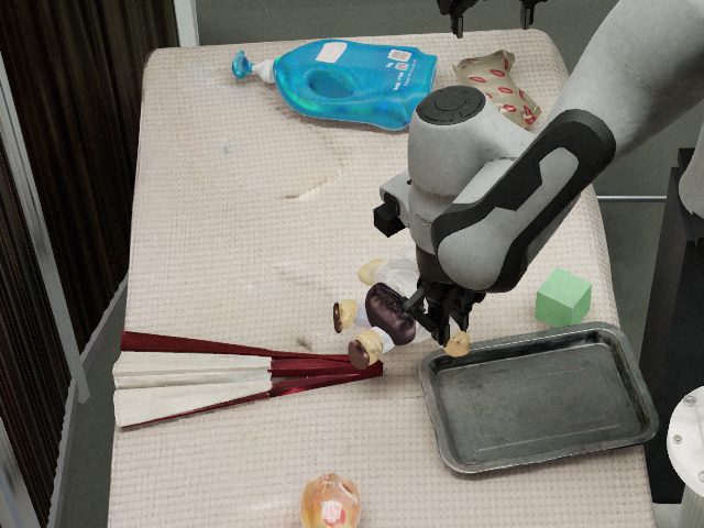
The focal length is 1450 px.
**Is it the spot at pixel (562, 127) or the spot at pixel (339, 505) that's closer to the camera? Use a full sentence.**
Of the spot at pixel (562, 127) and the spot at pixel (339, 505), nearest the camera position is the spot at pixel (562, 127).

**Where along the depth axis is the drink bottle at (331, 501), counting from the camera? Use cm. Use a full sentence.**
In this image, the depth of the drink bottle at (331, 501) is roughly 155 cm.

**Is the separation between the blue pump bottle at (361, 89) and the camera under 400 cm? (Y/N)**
Y

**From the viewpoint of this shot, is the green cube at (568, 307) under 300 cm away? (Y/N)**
Y

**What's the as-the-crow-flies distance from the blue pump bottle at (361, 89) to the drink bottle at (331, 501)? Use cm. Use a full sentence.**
In the real scene, the blue pump bottle at (361, 89) and the drink bottle at (331, 501) are separated by 69 cm, point to point.

